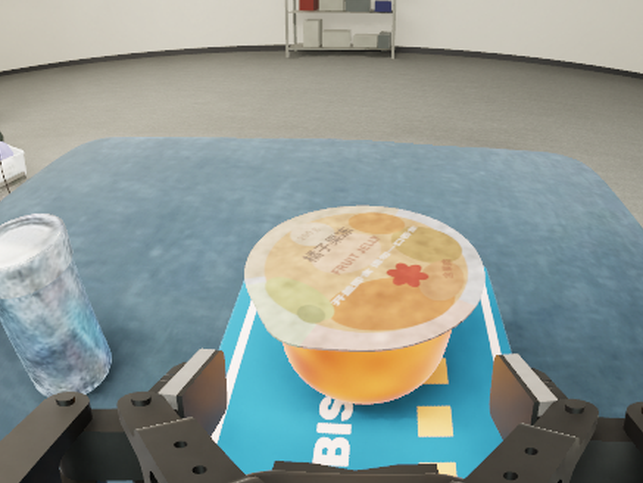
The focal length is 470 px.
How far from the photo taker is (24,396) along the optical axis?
9.48 inches

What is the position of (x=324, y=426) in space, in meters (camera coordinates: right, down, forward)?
(0.000, 0.073, 0.175)

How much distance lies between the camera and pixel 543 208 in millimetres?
422

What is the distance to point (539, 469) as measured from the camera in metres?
0.065

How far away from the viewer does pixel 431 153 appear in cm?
54.2

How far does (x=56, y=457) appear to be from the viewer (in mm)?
78

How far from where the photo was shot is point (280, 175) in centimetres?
49.6

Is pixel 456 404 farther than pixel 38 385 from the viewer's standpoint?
No

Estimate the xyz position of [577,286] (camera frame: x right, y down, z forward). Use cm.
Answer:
(19.4, 3.6, 31.7)

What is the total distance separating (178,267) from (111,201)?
162mm

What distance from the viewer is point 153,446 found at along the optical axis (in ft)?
0.243

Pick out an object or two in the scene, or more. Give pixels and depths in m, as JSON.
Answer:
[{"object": "orange cup", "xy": [372, 330], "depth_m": 0.142}, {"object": "cylindrical container", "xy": [37, 320], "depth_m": 0.209}]

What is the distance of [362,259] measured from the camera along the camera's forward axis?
6.87 inches

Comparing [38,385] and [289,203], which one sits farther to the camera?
[289,203]

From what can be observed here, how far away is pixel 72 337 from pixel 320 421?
0.146 m

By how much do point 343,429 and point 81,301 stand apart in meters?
0.159

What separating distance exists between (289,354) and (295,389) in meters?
0.025

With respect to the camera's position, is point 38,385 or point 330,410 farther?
point 38,385
